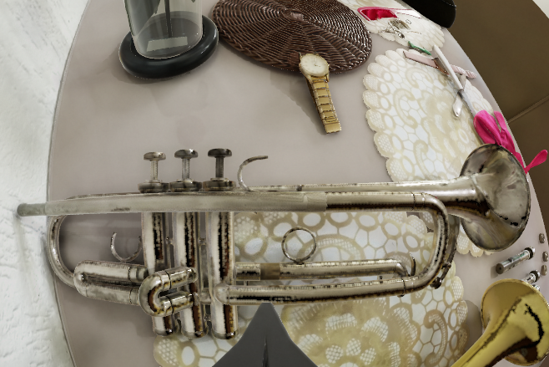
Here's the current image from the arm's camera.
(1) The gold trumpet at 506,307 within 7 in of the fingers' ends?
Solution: Nope.
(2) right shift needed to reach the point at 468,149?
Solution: Yep.
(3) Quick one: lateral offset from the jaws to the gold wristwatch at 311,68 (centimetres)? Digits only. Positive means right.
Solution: 5.0
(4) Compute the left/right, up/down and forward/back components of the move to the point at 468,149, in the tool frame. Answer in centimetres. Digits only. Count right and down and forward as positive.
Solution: [30.7, -5.2, 24.1]
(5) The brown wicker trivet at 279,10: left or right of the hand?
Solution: right
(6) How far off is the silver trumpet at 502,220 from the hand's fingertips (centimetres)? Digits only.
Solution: 25.2
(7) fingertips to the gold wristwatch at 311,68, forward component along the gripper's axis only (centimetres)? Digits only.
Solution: 22.2
